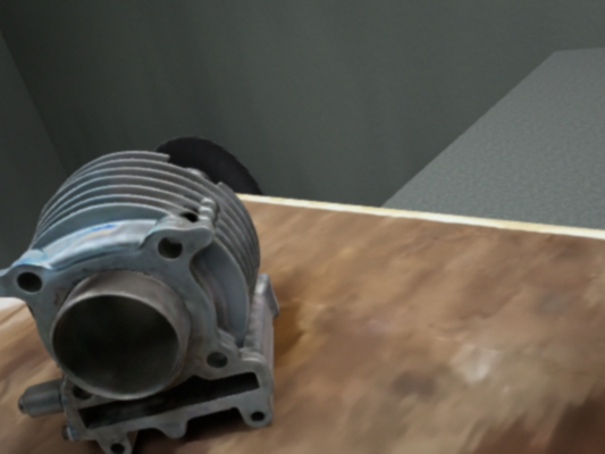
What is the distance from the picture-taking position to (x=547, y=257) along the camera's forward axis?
0.384m

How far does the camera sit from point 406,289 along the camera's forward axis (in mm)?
392

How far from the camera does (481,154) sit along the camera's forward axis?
0.653 metres

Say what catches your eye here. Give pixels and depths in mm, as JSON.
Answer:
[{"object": "silver cylinder block", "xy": [145, 241], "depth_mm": 271}]

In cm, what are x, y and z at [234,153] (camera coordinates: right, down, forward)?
(-16.1, -17.3, 151.3)

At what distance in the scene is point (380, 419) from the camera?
0.303 meters

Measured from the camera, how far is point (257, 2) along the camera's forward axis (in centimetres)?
123.7

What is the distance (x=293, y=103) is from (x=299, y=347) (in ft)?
3.271

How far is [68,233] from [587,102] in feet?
1.983

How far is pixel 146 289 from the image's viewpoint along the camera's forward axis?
270 millimetres

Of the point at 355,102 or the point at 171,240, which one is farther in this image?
the point at 355,102

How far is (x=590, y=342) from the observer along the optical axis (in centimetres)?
31.2

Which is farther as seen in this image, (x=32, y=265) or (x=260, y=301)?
(x=260, y=301)

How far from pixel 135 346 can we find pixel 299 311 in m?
0.117

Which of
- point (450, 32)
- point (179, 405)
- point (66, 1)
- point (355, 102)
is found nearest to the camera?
point (179, 405)

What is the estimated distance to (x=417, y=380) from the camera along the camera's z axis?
320mm

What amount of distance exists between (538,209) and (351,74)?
2.344ft

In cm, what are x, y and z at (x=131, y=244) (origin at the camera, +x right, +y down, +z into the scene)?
(-7.3, 0.7, 27.2)
